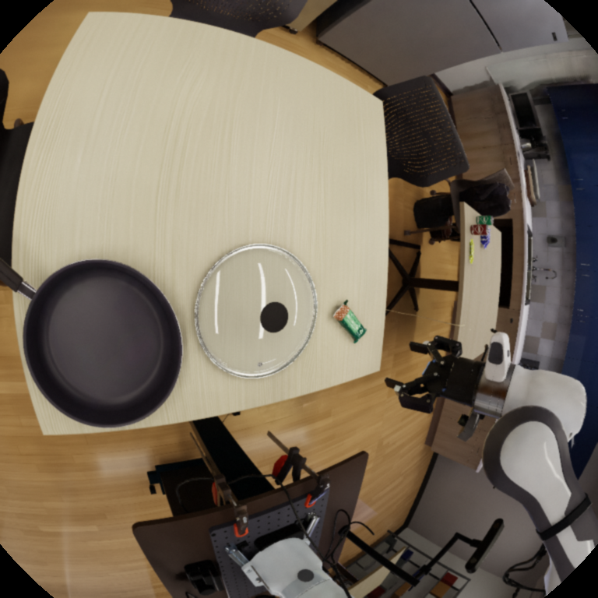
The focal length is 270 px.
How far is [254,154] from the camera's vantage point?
49.0 centimetres

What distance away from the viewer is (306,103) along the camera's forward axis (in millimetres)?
541

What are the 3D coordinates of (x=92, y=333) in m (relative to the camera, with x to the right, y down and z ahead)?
(-0.351, 0.059, 0.356)

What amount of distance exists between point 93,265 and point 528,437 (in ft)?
1.938

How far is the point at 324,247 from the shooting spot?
2.029ft

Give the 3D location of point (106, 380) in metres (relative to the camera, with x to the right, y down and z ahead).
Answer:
(-0.344, 0.145, 0.373)

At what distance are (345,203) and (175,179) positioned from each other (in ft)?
1.351

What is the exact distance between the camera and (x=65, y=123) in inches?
10.53

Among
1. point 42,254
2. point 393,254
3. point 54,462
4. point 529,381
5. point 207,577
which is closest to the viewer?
point 529,381

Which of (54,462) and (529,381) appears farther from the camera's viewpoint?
(54,462)

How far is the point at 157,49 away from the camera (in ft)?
1.058

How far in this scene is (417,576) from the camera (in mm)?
395

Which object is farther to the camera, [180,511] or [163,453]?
[163,453]

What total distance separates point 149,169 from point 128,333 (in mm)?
291

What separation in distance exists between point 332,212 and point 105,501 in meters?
1.767

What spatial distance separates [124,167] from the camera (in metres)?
0.355

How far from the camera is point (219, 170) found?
17.93 inches
